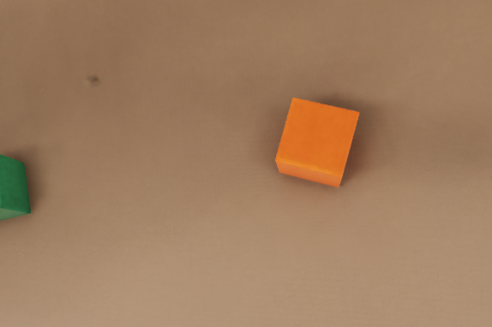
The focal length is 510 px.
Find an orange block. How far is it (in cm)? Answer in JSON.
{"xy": [302, 156], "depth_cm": 36.5}
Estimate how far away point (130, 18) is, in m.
0.462
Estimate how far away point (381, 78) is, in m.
0.412
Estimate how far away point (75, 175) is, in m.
0.452
